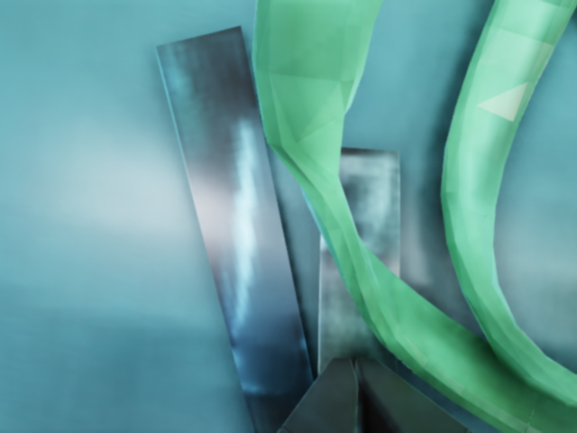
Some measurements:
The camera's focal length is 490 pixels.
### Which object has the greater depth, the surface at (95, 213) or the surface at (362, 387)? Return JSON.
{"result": "surface at (95, 213)"}

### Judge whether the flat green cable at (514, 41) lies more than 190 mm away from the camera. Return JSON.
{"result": false}

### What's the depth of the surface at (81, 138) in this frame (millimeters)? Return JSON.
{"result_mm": 112}

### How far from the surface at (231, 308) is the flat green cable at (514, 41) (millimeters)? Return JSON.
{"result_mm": 81}

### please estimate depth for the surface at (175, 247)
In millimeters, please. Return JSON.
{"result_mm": 111}

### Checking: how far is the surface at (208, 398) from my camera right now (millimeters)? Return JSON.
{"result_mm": 111}

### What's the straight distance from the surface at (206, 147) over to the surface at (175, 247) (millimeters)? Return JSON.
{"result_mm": 24}

